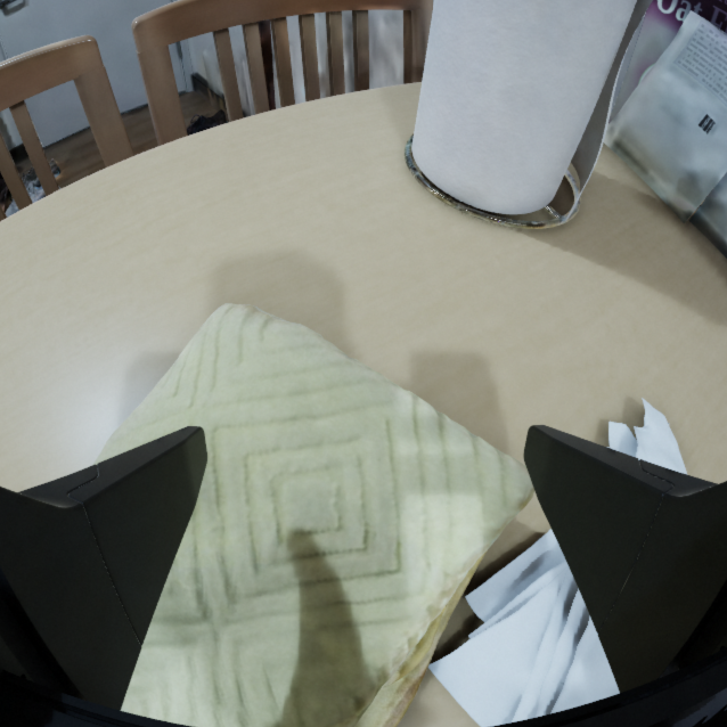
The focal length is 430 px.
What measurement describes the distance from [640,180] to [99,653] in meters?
0.551

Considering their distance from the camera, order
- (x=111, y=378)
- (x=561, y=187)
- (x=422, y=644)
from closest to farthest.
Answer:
(x=422, y=644), (x=111, y=378), (x=561, y=187)

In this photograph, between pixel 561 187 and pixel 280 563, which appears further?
pixel 561 187

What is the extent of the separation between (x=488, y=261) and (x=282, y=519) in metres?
0.221

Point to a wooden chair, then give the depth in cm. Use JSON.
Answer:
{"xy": [114, 147], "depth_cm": 43.9}

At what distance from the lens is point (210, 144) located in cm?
34.2

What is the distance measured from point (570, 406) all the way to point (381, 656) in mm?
170

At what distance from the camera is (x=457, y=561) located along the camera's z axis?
13.6 cm

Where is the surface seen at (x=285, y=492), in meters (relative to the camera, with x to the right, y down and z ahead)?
(-0.026, 0.044, 0.140)

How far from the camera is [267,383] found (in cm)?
15.8

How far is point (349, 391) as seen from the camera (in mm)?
156

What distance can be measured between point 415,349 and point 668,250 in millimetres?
285

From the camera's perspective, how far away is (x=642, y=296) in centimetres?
28.2

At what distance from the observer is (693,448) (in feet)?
0.717

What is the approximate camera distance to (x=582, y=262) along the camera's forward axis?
293mm

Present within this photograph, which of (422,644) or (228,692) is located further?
(422,644)

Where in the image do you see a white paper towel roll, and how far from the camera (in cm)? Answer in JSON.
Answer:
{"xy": [512, 122], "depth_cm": 23.3}

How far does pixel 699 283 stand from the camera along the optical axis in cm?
30.4

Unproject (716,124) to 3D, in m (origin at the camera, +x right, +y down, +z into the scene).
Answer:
(0.354, -0.235, 0.279)
